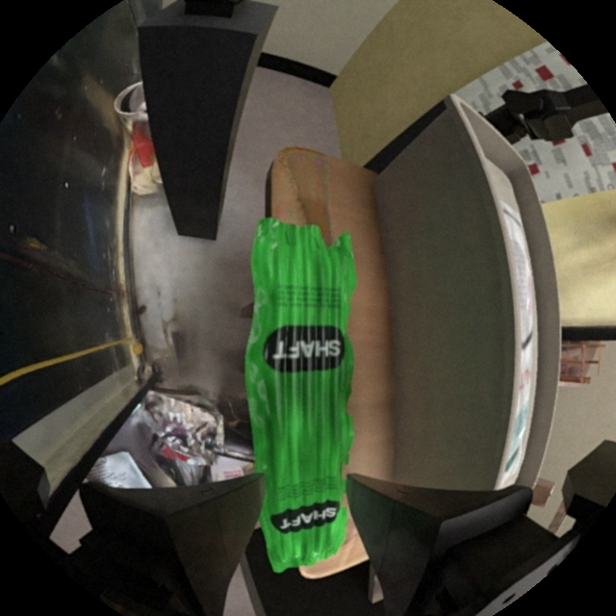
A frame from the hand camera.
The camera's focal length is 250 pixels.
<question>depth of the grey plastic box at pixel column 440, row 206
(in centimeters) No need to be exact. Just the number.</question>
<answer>11</answer>
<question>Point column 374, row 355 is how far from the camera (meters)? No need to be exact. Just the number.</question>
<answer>0.15</answer>
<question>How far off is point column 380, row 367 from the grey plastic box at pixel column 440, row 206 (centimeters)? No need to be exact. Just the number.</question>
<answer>10</answer>
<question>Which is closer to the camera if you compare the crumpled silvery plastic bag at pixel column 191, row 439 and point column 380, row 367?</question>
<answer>point column 380, row 367</answer>
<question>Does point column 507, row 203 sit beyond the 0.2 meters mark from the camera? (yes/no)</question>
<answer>no</answer>
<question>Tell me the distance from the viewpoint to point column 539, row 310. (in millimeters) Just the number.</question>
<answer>126</answer>
